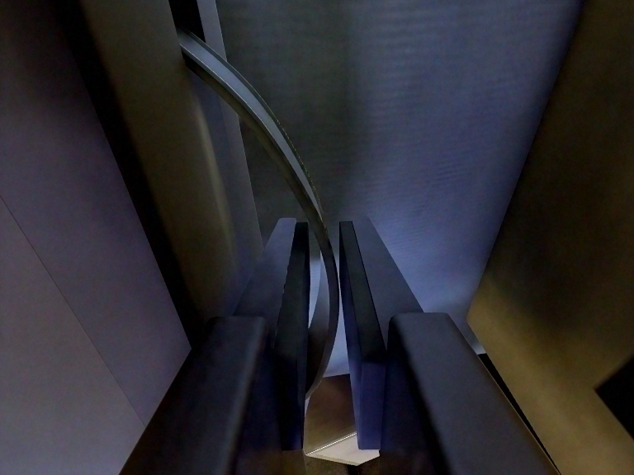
Q: Assess if point (385, 49) is at a larger distance from the camera than point (266, 171).
A: nope
Q: I want the depth gap: how far behind point (192, 21) is point (450, 121) (inches)? Round it. Answer in a sentence.
A: Along the optical axis, point (450, 121) is offset behind point (192, 21) by 5 in.
Q: Could you figure out which of point (433, 39) and point (54, 389) is farther away? Answer in a sentence.
A: As for point (433, 39) and point (54, 389), the farther away is point (433, 39).
Q: Find the depth of point (602, 104). In inches, please. Round it. Tell me briefly.
A: The picture puts point (602, 104) at a depth of 6 in.
Q: Point (192, 21) and point (602, 104): distance (inches)? Round it. Tell me briefly.
A: Between point (192, 21) and point (602, 104), the distance is 7 in.
